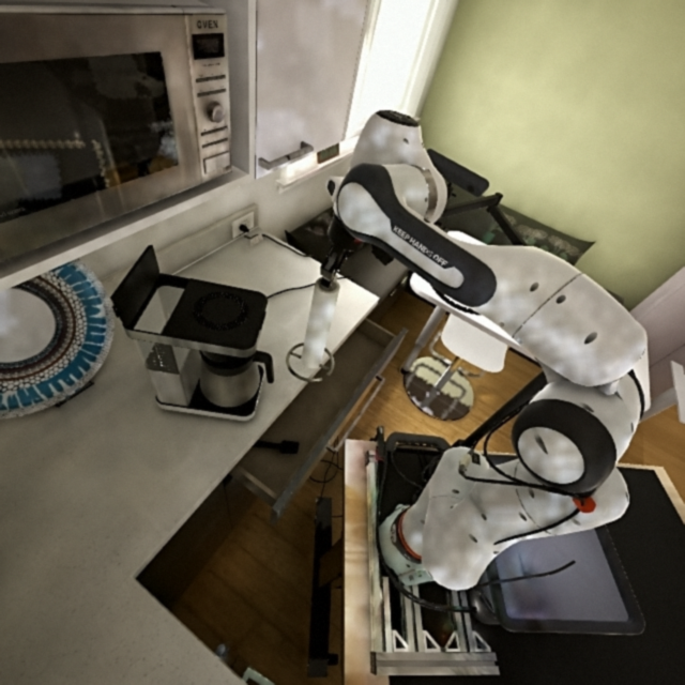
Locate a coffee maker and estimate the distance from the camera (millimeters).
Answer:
(224,394), 879 millimeters

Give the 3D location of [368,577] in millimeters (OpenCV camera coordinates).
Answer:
(67, 603, 892)

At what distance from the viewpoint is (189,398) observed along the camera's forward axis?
919 millimetres

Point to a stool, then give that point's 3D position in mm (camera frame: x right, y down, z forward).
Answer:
[448, 391], at (713, 326, 2325)

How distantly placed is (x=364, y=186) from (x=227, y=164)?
425 millimetres

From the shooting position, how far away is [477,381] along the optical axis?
96.50 inches

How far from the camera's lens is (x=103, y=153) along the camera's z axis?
1.681ft

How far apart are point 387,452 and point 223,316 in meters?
0.646

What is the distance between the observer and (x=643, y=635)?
928 millimetres

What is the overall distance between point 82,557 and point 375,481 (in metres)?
0.695

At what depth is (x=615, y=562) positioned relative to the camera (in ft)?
2.562

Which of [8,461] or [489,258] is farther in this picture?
[8,461]

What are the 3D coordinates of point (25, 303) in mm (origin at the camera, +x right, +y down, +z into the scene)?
(-743, -91, 813)

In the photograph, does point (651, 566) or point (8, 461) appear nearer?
point (8, 461)

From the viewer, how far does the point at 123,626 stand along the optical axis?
2.164 ft

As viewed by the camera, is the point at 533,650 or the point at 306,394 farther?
the point at 306,394

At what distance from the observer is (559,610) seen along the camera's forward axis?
0.736 metres

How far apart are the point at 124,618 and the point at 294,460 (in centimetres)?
52.0

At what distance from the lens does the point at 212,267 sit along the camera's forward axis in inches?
51.87
